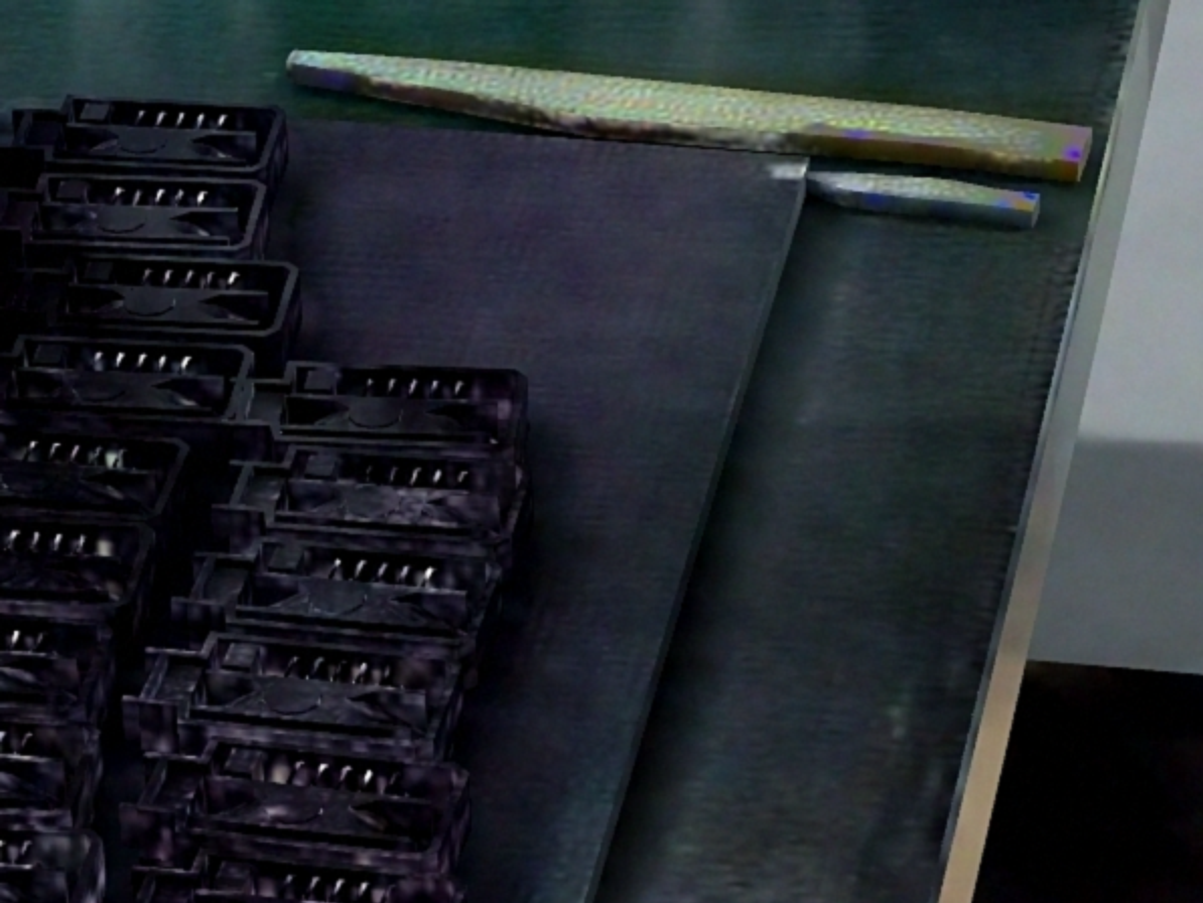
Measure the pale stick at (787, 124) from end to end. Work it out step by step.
Real size ≈ 10.9 cm
Edges: (286, 75), (1087, 154)
Apparent size = √((1087 - 286)² + (154 - 75)²) = 805 px
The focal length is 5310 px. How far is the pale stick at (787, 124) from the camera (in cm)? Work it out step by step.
Distance = focal length · real size / apparent size = 5310 · 10.9 / 805 = 71.9 cm
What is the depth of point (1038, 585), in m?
0.66
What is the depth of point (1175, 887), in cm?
117.2
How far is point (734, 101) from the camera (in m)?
0.70
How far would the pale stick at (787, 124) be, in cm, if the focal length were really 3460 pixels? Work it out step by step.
Distance = focal length · real size / apparent size = 3460 · 10.9 / 805 = 46.8 cm
